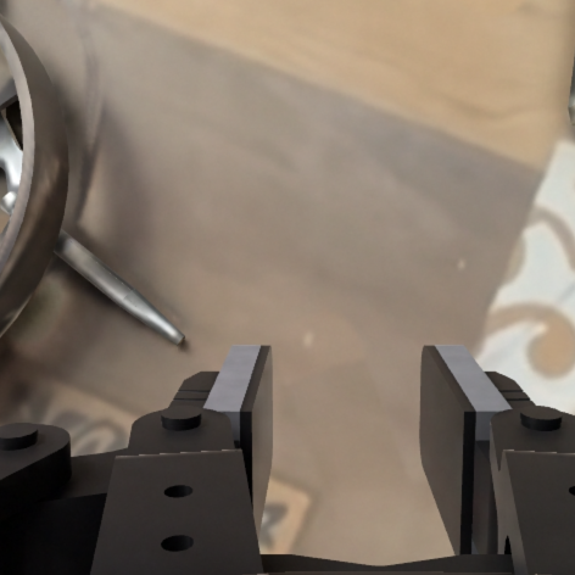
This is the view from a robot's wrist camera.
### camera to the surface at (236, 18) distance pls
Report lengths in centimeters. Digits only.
27.7

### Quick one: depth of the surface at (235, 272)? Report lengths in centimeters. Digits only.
26.3

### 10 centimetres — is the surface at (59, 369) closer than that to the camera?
no

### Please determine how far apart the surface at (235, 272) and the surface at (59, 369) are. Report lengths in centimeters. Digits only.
6.4

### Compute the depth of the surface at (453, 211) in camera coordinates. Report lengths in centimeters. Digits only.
25.9

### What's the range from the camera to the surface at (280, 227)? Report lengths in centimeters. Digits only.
26.4

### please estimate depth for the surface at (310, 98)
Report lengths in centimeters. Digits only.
27.0

